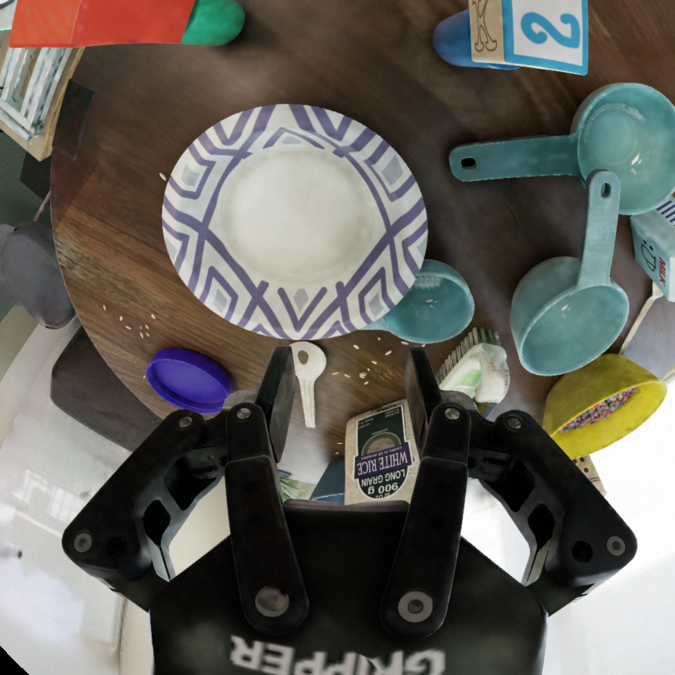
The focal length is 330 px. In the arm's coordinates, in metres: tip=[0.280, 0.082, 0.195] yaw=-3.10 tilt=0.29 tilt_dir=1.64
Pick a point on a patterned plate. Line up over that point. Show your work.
Patterned plate: at (248, 217)
Where the gripper would land: (350, 243)
Gap right in the image ≈ -0.065 m
Gap up in the image ≈ 0.022 m
Image right, in the arm's axes = (cos(yaw), sin(yaw)) = (cos(-3.10), sin(-3.10)) = (-0.999, -0.042)
Image up, in the arm's axes = (-sin(yaw), cos(yaw)) = (0.042, -0.999)
Move = gap right × image right + gap up × image up = -0.065 × (-0.999, -0.042) + 0.022 × (0.042, -0.999) = (0.066, -0.019) m
Goal = tip + move = (0.280, 0.082) + (0.066, -0.019) = (0.346, 0.063) m
Distance to move = √(0.066² + (-0.019)²) = 0.069 m
Already lined up (within 0.02 m)? 0.069 ≥ 0.02, so no
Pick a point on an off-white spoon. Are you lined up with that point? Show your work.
Off-white spoon: at (308, 373)
Where the gripper would land: (350, 243)
Gap right in the image ≈ -0.040 m
Gap up in the image ≈ -0.136 m
Image right, in the arm's axes = (cos(yaw), sin(yaw)) = (cos(-3.10), sin(-3.10)) = (-0.999, -0.042)
Image up, in the arm's axes = (-sin(yaw), cos(yaw)) = (0.042, -0.999)
Move = gap right × image right + gap up × image up = -0.040 × (-0.999, -0.042) + (-0.136) × (0.042, -0.999) = (0.034, 0.138) m
Goal = tip + move = (0.280, 0.082) + (0.034, 0.138) = (0.314, 0.220) m
Distance to move = √(0.034² + 0.138²) = 0.142 m
Lined up (within 0.02 m)? 0.142 ≥ 0.02, so no
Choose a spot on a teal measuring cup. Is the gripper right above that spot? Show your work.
Teal measuring cup: at (565, 332)
Where the gripper would land: (350, 243)
Gap right in the image ≈ 0.180 m
Gap up in the image ≈ -0.063 m
Image right, in the arm's axes = (cos(yaw), sin(yaw)) = (cos(-3.10), sin(-3.10)) = (-0.999, -0.042)
Image up, in the arm's axes = (-sin(yaw), cos(yaw)) = (0.042, -0.999)
Move = gap right × image right + gap up × image up = 0.180 × (-0.999, -0.042) + (-0.063) × (0.042, -0.999) = (-0.182, 0.055) m
Goal = tip + move = (0.280, 0.082) + (-0.182, 0.055) = (0.098, 0.137) m
Distance to move = √((-0.182)² + 0.055²) = 0.190 m
Lined up (within 0.02 m)? 0.190 ≥ 0.02, so no
